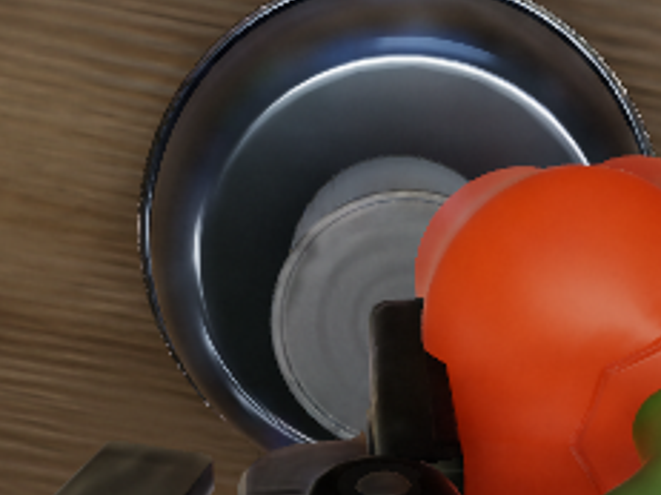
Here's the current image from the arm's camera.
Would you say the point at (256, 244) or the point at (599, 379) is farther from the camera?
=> point at (256, 244)
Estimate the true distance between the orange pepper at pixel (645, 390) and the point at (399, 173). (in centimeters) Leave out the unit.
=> 13.8
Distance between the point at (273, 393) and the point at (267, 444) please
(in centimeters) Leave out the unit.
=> 1.4
